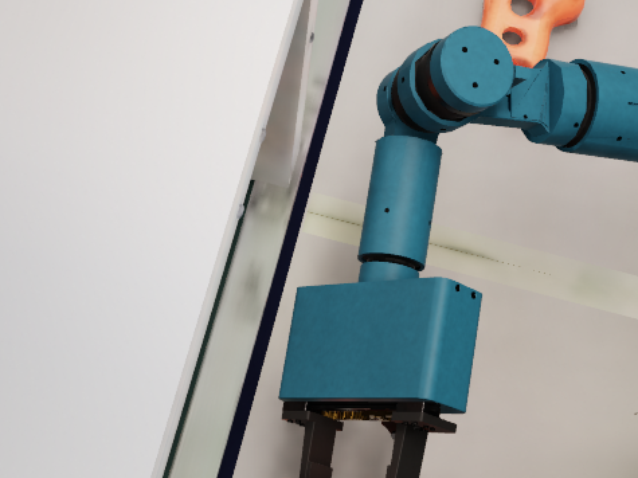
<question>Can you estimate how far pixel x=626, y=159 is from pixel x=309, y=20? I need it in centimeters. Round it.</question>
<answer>25</answer>
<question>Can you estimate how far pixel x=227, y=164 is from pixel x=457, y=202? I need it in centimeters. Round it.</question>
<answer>58</answer>
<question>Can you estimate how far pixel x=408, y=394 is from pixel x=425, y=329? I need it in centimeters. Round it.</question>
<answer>4</answer>
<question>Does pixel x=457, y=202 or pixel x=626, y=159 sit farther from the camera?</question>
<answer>pixel x=457, y=202</answer>
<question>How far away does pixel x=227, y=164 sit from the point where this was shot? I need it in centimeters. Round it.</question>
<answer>80</answer>
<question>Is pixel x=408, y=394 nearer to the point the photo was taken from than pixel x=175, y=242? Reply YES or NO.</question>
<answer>NO</answer>
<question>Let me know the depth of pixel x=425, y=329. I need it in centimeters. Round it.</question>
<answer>101</answer>
